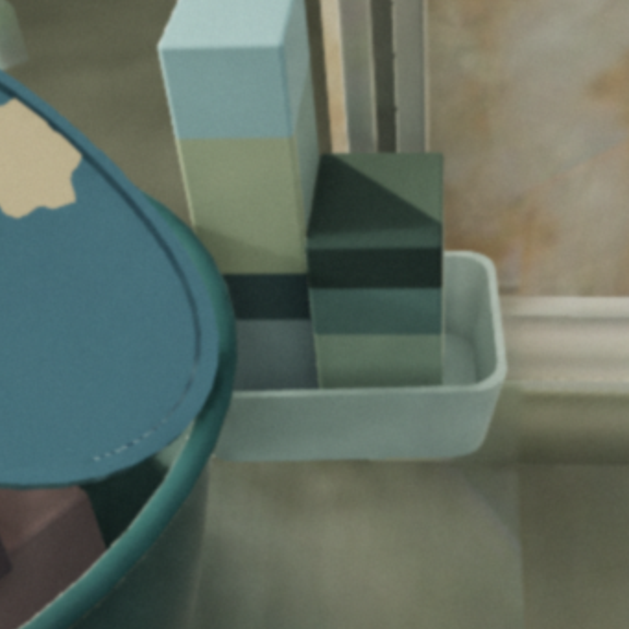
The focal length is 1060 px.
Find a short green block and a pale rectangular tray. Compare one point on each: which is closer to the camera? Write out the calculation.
Short green block: pixel (345, 249), depth ~ 32.8 cm
Pale rectangular tray: pixel (277, 417), depth ~ 36.8 cm
Compare the depths: 32.8 < 36.8
Closer: short green block
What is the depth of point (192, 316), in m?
0.28
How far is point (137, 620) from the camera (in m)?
0.27
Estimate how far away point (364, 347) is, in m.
0.35
